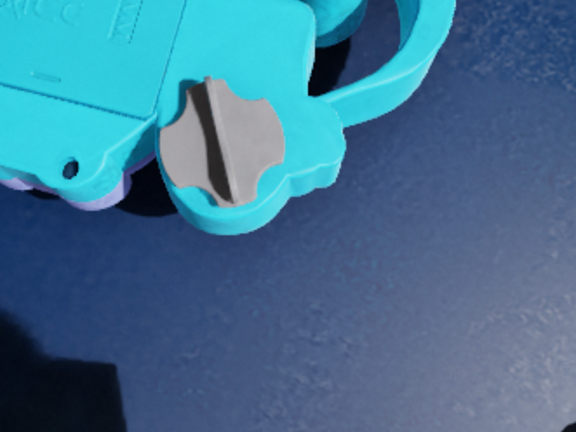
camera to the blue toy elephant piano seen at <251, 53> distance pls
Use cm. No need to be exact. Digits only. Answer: 14
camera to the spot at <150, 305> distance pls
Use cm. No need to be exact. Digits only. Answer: 17
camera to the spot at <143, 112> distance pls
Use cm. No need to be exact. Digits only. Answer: 13
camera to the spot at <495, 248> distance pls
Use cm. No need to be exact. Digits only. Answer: 18
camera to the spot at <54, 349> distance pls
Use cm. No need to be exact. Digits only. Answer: 17
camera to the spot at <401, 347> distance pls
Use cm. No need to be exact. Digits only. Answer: 17
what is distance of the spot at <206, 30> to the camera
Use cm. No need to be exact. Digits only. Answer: 14
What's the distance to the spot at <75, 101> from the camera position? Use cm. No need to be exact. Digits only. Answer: 13
